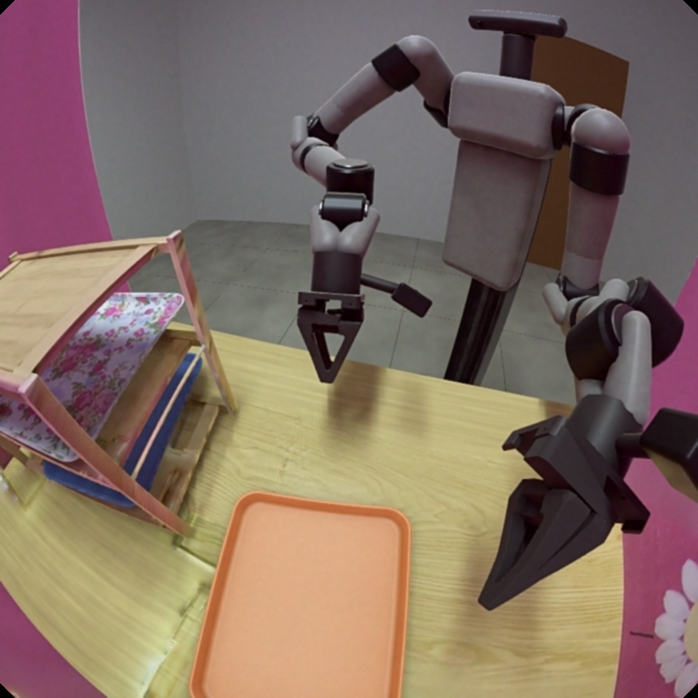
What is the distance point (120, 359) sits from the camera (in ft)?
1.159

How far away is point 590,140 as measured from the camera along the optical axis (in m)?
0.284

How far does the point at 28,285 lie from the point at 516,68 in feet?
2.540

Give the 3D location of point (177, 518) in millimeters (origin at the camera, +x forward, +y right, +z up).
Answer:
(321, -202, -199)

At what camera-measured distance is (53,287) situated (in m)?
0.245

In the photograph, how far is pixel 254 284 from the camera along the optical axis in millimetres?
2210

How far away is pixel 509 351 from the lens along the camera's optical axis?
174.6cm

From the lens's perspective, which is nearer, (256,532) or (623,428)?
(623,428)

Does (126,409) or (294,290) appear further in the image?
(294,290)

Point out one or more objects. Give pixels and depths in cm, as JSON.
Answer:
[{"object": "wooden tray rack", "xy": [47, 283], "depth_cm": 25.4}]

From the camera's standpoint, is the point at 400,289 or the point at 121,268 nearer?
the point at 121,268

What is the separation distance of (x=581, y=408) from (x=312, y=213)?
1.145 feet

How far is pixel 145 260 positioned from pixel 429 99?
22.86 inches

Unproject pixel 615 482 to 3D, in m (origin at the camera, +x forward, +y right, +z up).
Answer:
(0.133, 0.148, -0.074)

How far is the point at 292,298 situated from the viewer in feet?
6.810

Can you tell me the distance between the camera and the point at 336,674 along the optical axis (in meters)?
0.233

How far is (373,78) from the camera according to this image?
46.0 cm

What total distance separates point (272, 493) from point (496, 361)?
5.178 feet
